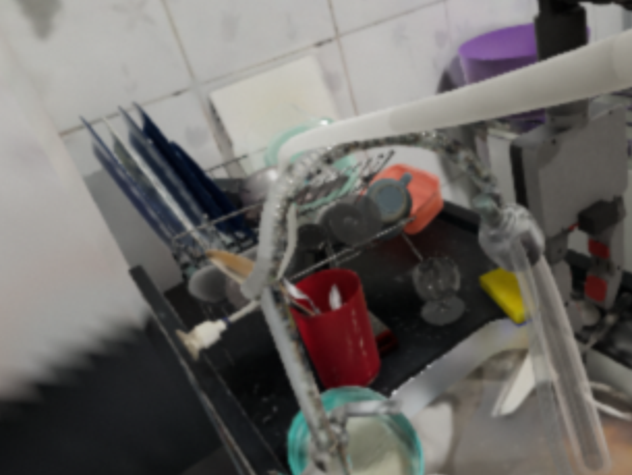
The translucent column at x=516, y=233 is at a depth of 397 millimeters.
The nearer to the camera, of the spot at x=239, y=84 and the spot at x=324, y=341, is the spot at x=324, y=341.
Compared with the spot at x=320, y=131, the spot at x=585, y=198 is farther from the lens by 407 millimeters.
